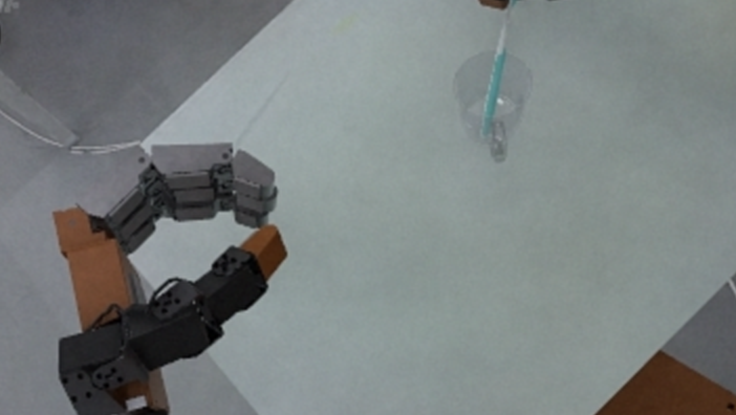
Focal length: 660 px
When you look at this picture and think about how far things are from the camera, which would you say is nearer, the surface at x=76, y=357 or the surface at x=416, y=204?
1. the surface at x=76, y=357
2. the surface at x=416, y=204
1. the surface at x=76, y=357
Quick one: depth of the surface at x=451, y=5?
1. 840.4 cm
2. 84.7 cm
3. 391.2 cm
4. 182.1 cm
2. 84.7 cm
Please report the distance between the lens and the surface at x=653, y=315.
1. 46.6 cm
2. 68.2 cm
2. 68.2 cm
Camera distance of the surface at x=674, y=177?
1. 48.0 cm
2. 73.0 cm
2. 73.0 cm
